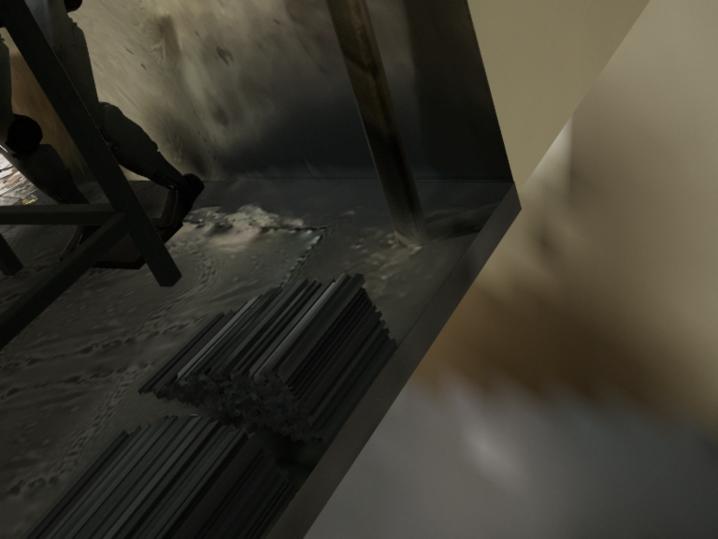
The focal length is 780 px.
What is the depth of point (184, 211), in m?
2.09
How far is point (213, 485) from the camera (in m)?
1.06
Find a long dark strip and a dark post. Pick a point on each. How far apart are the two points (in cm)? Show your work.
Long dark strip: at (151, 444), depth ~ 122.5 cm
Dark post: at (371, 79), depth ~ 146.3 cm
Difference in the image plane ~ 72.1 cm
Depth difference = 146.3 - 122.5 = 23.8 cm
Total distance = sqrt(difference in the image plane**2 + depth difference**2) = sqrt(72.1**2 + 23.8**2) = 75.9 cm
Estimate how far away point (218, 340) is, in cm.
145.9
